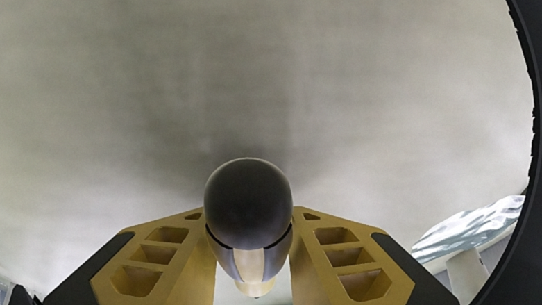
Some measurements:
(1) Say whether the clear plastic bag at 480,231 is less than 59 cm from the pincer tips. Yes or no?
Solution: Yes
